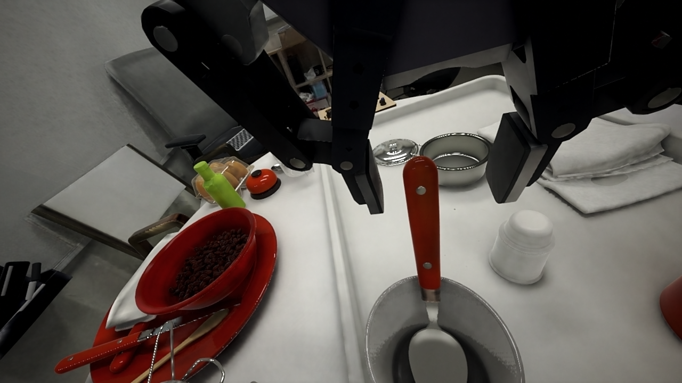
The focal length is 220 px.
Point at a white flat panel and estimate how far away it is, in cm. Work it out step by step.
Pixel: (133, 182)
Edges: (93, 239), (151, 157)
Apparent size = √((151 - 93)² + (239 - 157)²) = 100 px
Real size ≈ 45.3 cm
Depth = focal length × real size / apparent size = 220 × 45.3 / 100 = 99.7 cm
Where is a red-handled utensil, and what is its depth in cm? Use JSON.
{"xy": [445, 351], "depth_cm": 17.0}
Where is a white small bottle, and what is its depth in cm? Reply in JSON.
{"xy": [522, 229], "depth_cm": 18.4}
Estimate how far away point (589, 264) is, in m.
0.212
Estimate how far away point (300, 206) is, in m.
0.407
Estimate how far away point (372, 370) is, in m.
0.124
